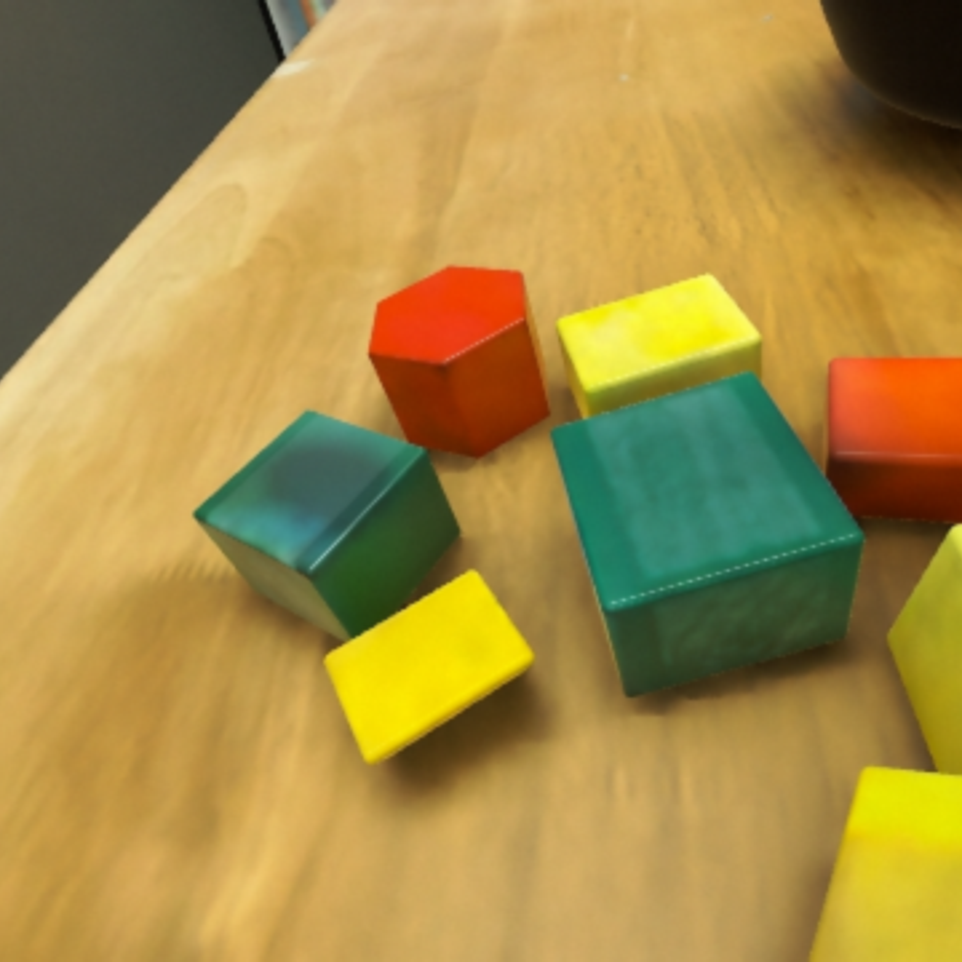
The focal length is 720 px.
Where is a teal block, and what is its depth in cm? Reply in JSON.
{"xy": [343, 519], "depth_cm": 12.5}
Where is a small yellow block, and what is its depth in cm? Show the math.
Position in the image: (468, 661)
Endpoints: (344, 713), (507, 616)
Apparent size = sqrt((507 - 344)**2 + (713 - 616)**2) = 190 px
Physical size ~ 2.8 cm
Distance = focal length * physical size / apparent size = 720 * 2.8 / 190 = 10.6 cm
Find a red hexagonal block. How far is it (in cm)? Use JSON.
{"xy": [455, 343], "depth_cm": 14.9}
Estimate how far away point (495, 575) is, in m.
0.14
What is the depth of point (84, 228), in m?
0.63
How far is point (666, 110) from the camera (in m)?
0.28
